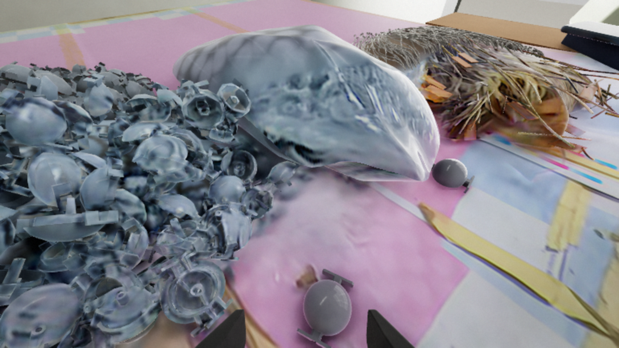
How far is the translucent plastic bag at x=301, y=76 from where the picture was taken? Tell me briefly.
The translucent plastic bag at x=301, y=76 sits 15.4 centimeters from the camera.
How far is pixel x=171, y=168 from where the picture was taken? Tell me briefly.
Pixel x=171, y=168 sits 11.3 centimeters from the camera.
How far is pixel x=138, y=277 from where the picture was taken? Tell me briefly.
Pixel x=138, y=277 sits 9.9 centimeters from the camera.
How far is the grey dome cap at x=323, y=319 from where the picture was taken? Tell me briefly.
The grey dome cap at x=323, y=319 sits 10.2 centimeters from the camera.
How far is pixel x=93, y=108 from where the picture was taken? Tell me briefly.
Pixel x=93, y=108 sits 14.9 centimeters from the camera.
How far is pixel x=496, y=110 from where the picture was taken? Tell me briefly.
Pixel x=496, y=110 sits 20.5 centimeters from the camera.
